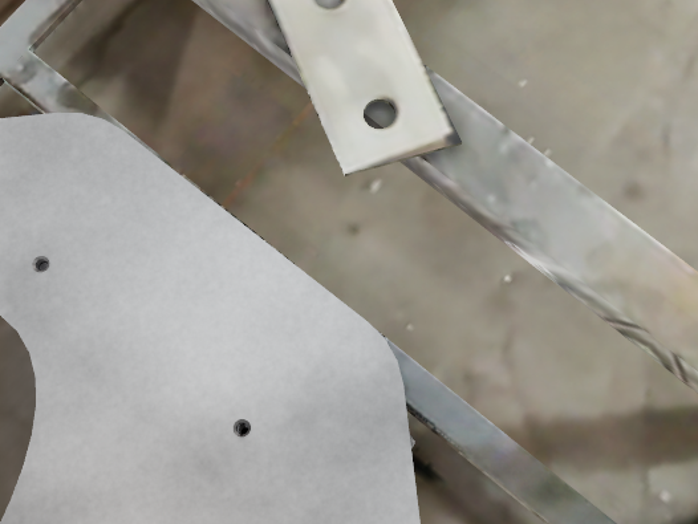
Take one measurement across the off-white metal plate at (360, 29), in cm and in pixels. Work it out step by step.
True size ≈ 5.0 cm
Edges: (304, 84), (410, 37)
Apparent size = √((410 − 304)² + (84 − 37)²) = 116 px
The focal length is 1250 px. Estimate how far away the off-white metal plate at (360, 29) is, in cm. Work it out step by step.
Distance = focal length × true size ÷ apparent size = 1250 × 5.0 ÷ 116 = 53.9 cm
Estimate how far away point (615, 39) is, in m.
1.446
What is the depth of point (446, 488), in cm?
128.3
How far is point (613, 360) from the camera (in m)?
1.331
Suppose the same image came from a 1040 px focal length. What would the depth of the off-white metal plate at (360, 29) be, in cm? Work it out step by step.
Distance = focal length × true size ÷ apparent size = 1040 × 5.0 ÷ 116 = 44.8 cm
